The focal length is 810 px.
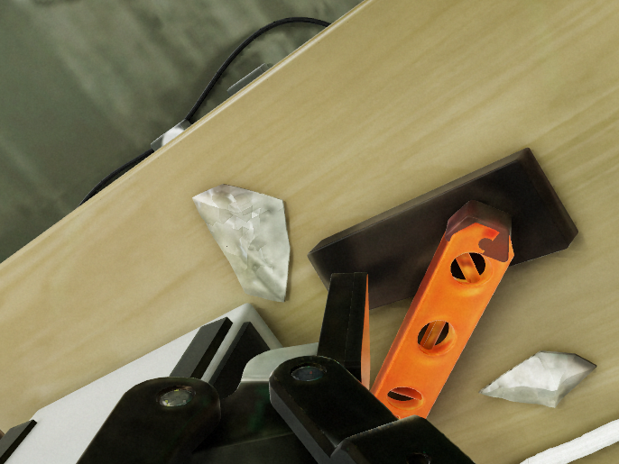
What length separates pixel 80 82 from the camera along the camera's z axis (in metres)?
1.34

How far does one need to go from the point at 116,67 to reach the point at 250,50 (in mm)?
228

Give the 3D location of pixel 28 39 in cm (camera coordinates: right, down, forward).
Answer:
(-45.3, -31.2, 132.7)

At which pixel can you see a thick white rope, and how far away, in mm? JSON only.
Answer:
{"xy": [605, 437], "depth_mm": 535}

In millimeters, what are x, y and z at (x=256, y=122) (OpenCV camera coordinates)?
(-33, -69, 509)

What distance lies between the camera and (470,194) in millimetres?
480

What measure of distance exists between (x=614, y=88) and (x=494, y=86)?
0.219ft

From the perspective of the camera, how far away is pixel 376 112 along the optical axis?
1.600 feet

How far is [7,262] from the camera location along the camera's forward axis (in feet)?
1.98

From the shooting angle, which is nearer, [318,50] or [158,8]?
[318,50]

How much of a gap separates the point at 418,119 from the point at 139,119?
36.73 inches

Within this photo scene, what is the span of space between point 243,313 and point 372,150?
0.481 ft

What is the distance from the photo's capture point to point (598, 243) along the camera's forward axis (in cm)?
49.0

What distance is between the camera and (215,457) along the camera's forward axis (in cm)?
11.2

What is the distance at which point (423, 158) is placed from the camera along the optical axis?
49.3 cm

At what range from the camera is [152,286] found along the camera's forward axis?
1.913ft

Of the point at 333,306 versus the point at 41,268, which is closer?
the point at 333,306

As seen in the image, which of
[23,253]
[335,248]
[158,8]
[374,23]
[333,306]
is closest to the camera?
[333,306]
